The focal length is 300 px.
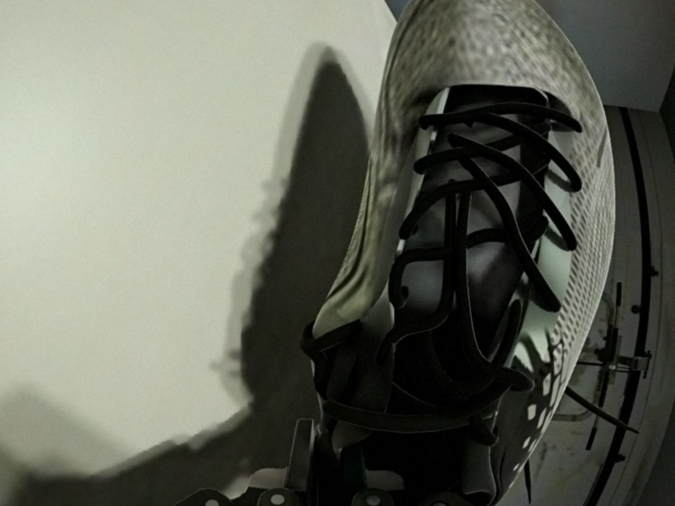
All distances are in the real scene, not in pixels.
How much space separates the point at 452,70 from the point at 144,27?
10.4 centimetres

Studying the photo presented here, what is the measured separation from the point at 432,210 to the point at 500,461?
0.074 metres

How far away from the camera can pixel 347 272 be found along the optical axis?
0.090 m

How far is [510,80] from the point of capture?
0.068 metres

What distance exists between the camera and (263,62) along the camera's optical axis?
11.8cm

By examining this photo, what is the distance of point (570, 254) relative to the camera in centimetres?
6.3

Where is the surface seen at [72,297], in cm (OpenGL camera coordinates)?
(-8.0, -1.3, -6.6)

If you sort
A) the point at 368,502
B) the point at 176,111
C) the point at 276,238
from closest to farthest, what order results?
the point at 368,502 < the point at 176,111 < the point at 276,238

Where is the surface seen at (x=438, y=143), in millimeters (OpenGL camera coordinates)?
(32, 34, -87)

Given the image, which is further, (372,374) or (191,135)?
(191,135)

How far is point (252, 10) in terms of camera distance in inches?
4.17

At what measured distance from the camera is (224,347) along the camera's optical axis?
0.118 metres

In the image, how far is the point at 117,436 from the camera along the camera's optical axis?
0.075m

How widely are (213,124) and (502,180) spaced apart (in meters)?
0.101

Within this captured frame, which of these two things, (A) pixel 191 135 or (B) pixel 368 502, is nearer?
(B) pixel 368 502

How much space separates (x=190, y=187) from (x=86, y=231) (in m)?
0.041

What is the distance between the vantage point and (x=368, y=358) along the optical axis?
0.073 meters

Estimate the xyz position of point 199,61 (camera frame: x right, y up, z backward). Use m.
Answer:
(-0.053, 0.074, -0.092)

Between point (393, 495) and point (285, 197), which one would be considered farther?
point (285, 197)

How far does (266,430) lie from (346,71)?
0.723ft

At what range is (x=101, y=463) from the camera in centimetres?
6.7

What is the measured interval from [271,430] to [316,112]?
6.95 inches

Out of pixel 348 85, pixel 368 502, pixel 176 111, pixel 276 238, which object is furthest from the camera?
pixel 348 85
